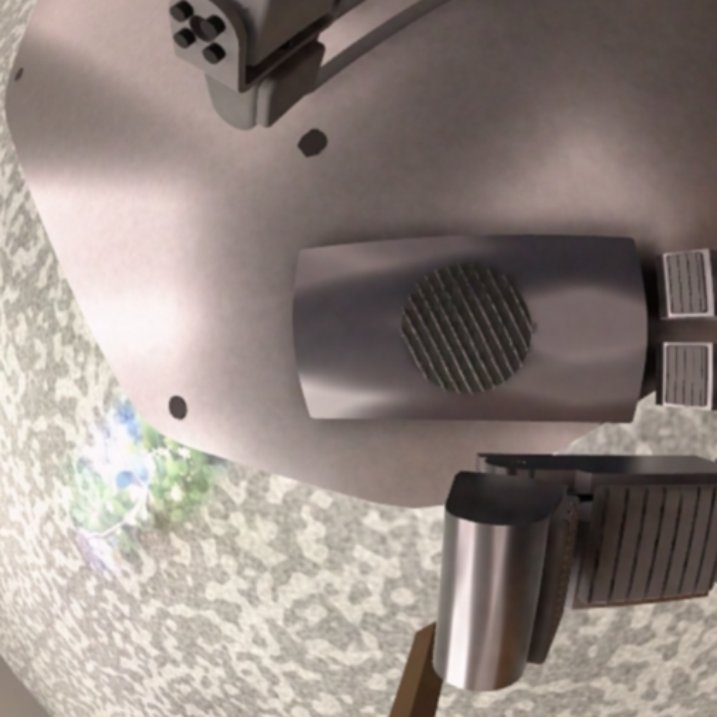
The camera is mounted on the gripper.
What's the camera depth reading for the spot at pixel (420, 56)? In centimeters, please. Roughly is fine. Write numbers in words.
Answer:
Seventeen centimetres.
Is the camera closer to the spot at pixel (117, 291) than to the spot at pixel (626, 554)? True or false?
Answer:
False.
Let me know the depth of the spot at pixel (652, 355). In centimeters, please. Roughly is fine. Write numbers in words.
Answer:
Fifteen centimetres.
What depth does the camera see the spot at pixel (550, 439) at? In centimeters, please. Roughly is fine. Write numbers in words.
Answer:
Seventeen centimetres.
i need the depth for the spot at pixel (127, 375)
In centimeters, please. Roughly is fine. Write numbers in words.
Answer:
Twenty-three centimetres.
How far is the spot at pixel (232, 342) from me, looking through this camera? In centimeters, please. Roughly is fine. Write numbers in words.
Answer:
Twenty-one centimetres.
